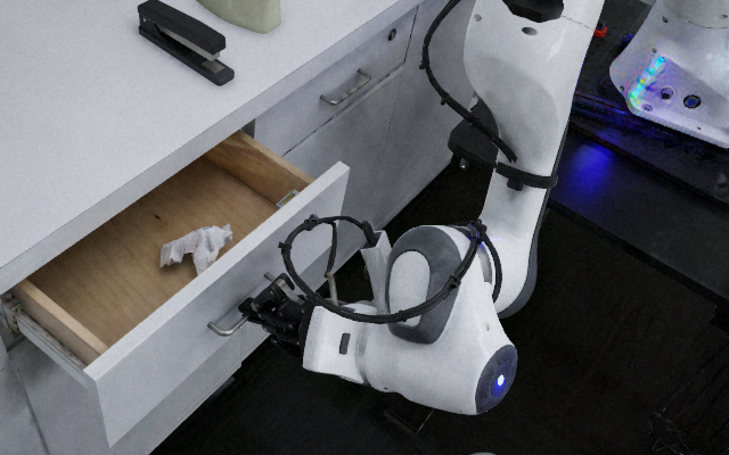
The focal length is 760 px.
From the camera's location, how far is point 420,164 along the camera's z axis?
1869 millimetres

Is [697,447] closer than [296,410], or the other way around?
[697,447]

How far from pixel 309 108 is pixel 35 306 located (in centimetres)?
52.9

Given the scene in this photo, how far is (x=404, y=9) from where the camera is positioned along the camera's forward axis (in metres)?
1.22

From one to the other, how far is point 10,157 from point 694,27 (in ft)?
2.88

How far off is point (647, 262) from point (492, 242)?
33.6 centimetres

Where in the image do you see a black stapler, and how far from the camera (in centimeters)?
[193, 49], 98.5 centimeters

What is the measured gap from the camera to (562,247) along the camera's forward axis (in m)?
2.06

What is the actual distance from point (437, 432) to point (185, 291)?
0.97 m

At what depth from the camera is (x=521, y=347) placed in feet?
6.00

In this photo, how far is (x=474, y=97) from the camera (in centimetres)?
224.7

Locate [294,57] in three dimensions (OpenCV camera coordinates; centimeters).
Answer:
(-9.7, -23.5, 105.1)

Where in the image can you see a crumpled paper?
(218, 237)

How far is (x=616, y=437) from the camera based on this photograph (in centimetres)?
171.2

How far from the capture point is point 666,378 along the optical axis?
1.84 m

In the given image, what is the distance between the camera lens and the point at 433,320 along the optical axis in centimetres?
70.0

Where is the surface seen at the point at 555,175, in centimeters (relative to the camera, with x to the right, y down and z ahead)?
(19.5, -5.3, 77.6)

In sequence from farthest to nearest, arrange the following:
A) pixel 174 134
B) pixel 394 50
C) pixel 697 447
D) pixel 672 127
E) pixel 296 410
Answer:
pixel 296 410
pixel 394 50
pixel 697 447
pixel 672 127
pixel 174 134

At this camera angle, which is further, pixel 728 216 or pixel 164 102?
pixel 728 216
